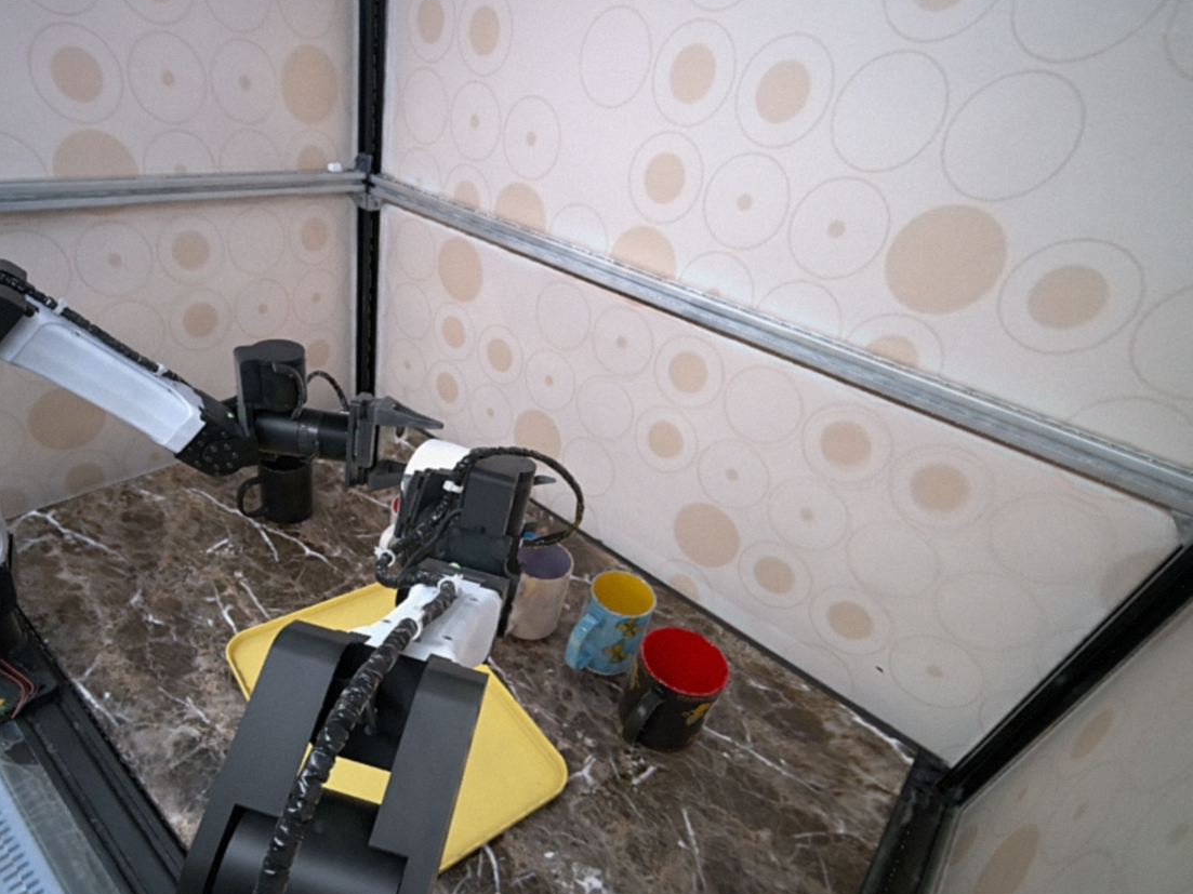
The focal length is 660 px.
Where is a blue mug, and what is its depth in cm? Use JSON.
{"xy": [607, 650], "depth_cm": 84.3}
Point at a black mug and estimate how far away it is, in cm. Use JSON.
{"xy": [296, 482], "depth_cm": 98.6}
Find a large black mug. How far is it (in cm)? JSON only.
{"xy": [679, 696], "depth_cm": 73.2}
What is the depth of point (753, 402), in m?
0.878
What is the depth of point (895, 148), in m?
0.673
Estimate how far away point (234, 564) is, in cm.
94.4
